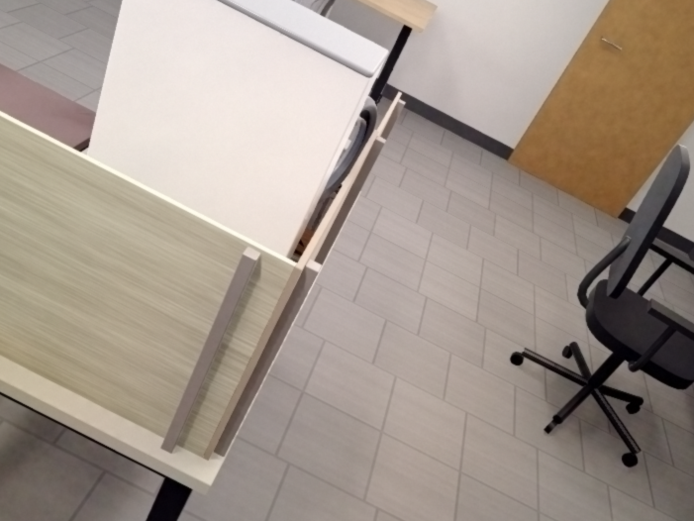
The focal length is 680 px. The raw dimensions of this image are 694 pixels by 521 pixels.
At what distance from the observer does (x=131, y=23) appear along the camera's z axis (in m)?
0.996

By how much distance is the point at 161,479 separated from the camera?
186.0 centimetres

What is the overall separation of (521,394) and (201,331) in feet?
7.075

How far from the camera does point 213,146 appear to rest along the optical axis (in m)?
1.066

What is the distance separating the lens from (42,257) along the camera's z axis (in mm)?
954

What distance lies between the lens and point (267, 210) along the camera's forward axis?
43.38 inches

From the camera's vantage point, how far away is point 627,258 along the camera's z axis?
98.41 inches

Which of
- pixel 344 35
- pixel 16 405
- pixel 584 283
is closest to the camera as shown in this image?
pixel 344 35

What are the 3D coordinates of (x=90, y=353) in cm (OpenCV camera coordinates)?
(-39.0, 14.1, 102.7)

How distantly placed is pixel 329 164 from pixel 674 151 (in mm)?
1967

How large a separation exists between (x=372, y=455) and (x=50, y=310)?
4.813 ft

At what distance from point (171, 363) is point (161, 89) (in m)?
0.416

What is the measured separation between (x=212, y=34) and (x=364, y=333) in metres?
1.876

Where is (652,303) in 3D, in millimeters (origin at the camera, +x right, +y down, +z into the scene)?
(1054, 149, 2363)

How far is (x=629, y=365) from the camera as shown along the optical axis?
2508 mm

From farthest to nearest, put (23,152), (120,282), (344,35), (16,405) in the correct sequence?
(16,405) → (344,35) → (120,282) → (23,152)

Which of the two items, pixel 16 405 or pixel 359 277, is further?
pixel 359 277

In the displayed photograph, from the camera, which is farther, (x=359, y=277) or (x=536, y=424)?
(x=359, y=277)

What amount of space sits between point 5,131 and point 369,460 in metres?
1.670

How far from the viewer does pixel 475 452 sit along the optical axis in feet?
8.085

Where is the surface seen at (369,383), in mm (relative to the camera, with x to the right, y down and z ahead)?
(84, 455, 2510)

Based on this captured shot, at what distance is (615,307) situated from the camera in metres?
2.721

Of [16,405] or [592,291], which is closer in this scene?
[16,405]
